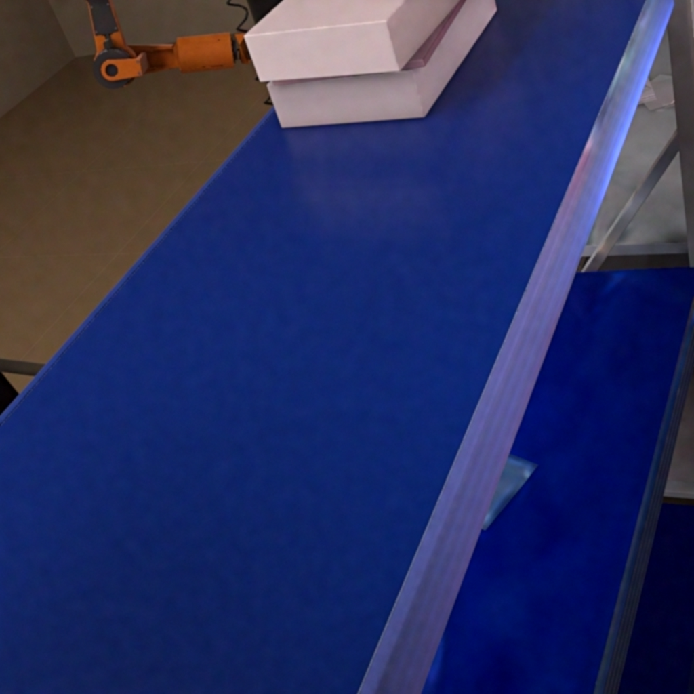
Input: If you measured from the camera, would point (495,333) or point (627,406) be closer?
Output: point (495,333)
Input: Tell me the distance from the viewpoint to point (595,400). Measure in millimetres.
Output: 1203
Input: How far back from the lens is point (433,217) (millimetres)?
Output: 818
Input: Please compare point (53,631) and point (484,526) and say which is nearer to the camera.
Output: point (53,631)
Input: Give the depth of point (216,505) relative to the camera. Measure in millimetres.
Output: 622
